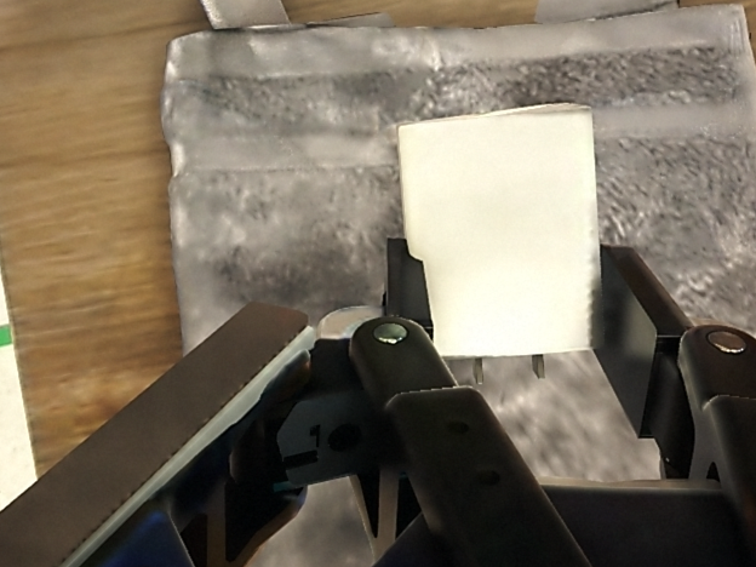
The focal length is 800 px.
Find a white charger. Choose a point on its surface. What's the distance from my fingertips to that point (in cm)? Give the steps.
Where the fingertips would meet: pixel (498, 284), depth ≈ 17.0 cm
White charger: pixel (537, 258), depth ≈ 15.4 cm
Ahead = object depth − fingertip depth = 15.4 − 17.0 = -1.6 cm
Right of the fingertips ≈ 0.5 cm
Down from the fingertips ≈ -0.7 cm
Straight-line distance = √(ahead² + right² + down²) = √((-1.6)² + 0.5² + (-0.7)²) = 1.8 cm
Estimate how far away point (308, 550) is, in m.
0.20
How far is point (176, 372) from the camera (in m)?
0.10
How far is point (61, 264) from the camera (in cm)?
23.0
